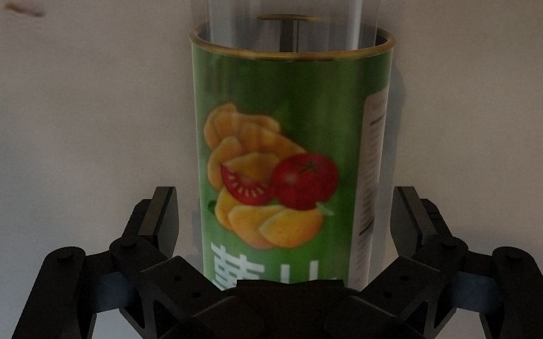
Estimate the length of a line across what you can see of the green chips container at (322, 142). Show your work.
Real span ≈ 6.2 cm
Edge pixels: (197, 152), (381, 153)
Span in pixels = √((381 − 197)² + (153 − 152)²) = 184 px
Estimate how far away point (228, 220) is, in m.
0.182
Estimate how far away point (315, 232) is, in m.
0.176
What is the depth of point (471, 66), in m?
0.221
